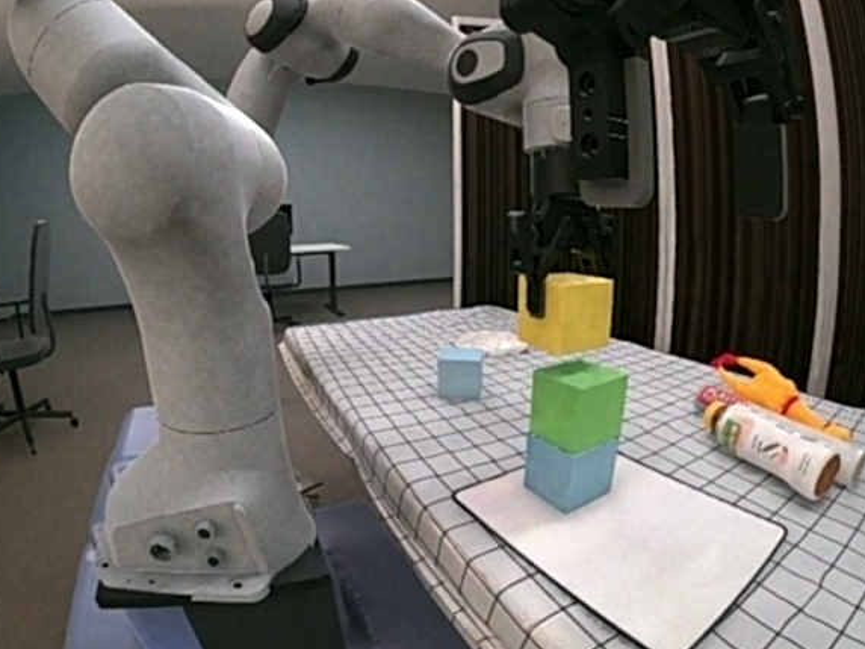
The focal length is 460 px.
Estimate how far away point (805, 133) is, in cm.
86.8
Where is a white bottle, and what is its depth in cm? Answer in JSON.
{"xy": [808, 463], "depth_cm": 36.0}
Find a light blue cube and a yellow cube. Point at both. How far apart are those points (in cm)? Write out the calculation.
Light blue cube: at (466, 365), depth ≈ 73.0 cm
Yellow cube: at (576, 316), depth ≈ 43.0 cm
Difference across the image ≈ 13.0 cm
Depth difference = 73.0 − 43.0 = 30.0 cm
Distance = √(difference across the image² + depth difference²) = √(13.0² + 30.0²) = 32.7 cm
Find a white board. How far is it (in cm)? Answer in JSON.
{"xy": [654, 563], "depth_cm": 32.6}
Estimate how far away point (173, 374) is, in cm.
29.0
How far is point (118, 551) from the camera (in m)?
0.278
